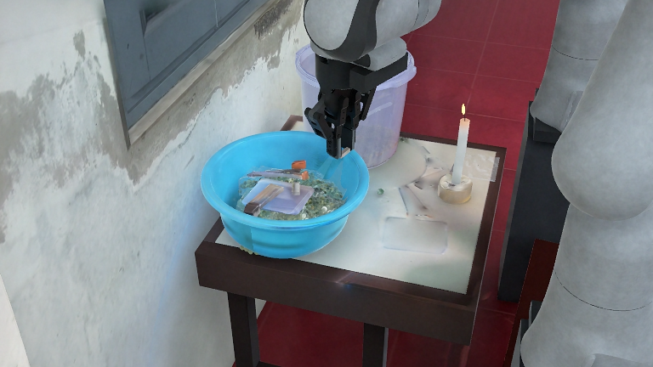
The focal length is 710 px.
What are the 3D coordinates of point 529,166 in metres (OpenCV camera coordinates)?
(0.390, -0.034, 1.364)

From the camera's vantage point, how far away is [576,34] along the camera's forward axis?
3.995 feet

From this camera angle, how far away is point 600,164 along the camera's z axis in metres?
0.588

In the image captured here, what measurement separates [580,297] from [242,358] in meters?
0.663

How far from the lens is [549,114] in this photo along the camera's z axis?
131.0 cm

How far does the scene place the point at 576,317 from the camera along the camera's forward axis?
2.533 ft

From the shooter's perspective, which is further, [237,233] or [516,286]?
[516,286]

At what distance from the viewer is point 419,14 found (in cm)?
82.5

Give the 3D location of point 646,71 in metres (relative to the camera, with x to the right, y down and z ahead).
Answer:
(0.263, -0.092, 0.584)

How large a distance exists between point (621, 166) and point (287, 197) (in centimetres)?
54.6

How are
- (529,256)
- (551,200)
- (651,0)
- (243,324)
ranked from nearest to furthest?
1. (651,0)
2. (243,324)
3. (551,200)
4. (529,256)

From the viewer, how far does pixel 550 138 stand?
1302mm

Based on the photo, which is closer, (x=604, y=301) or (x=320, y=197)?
(x=604, y=301)

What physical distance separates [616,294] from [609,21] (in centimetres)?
62.9

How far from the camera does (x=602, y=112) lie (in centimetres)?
59.8

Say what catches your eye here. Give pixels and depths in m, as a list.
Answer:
- brown lighter (255, 208): 1.005 m
- pea bag (326, 186): 1.099 m
- grey orange utensil (296, 175): 1.092 m
- candle holder (455, 186): 1.155 m

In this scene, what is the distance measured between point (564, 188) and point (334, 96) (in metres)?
0.422

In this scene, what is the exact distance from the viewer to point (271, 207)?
1019mm
